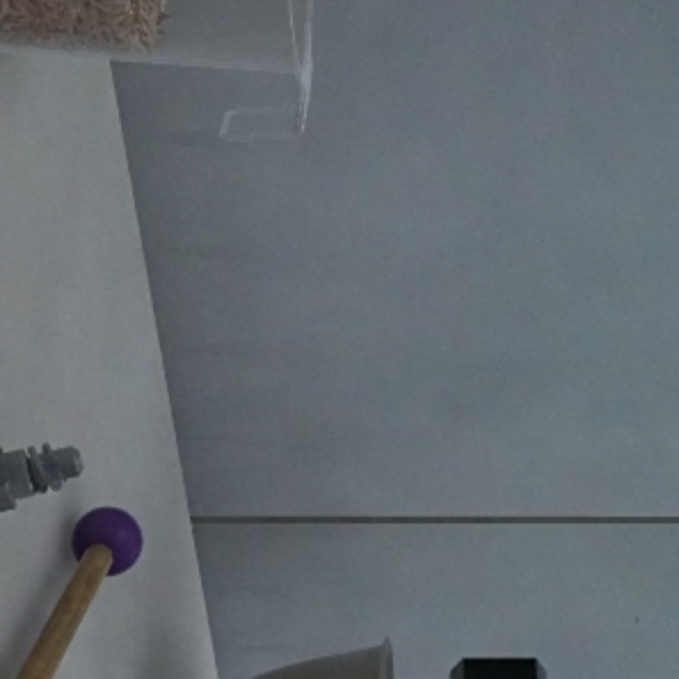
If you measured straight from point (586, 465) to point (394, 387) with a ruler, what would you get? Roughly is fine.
Looks like 10cm.
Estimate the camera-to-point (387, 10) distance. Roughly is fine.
Depth: 53cm.
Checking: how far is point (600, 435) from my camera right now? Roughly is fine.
Close to 65cm.
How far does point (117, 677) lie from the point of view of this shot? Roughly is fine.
I'd estimate 54cm.
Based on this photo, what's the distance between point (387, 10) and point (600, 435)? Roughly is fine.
Around 22cm.
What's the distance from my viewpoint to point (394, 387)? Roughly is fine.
Somewhere near 64cm.
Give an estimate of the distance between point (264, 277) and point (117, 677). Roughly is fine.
About 17cm, straight-line.
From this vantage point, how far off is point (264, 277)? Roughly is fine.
I'd say 61cm.
